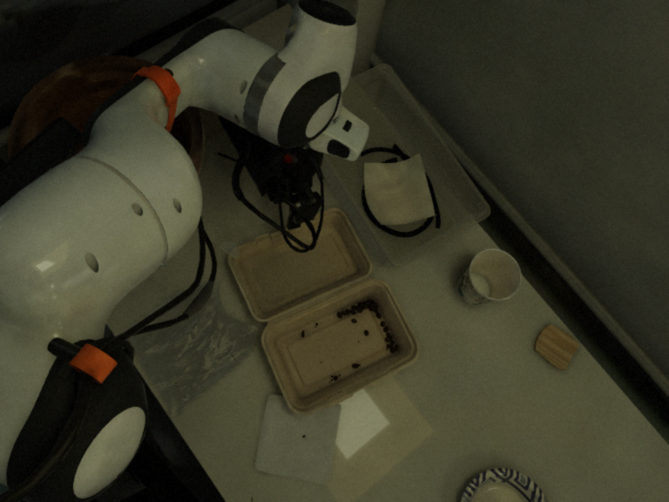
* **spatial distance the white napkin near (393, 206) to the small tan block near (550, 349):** 384 millimeters
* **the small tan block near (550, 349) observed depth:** 969 millimeters
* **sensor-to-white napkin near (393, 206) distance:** 1021 millimeters
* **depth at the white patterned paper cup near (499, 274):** 953 millimeters
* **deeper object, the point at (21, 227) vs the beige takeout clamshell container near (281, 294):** the beige takeout clamshell container near (281, 294)
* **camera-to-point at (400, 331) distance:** 936 millimeters
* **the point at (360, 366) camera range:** 936 millimeters
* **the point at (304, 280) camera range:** 960 millimeters
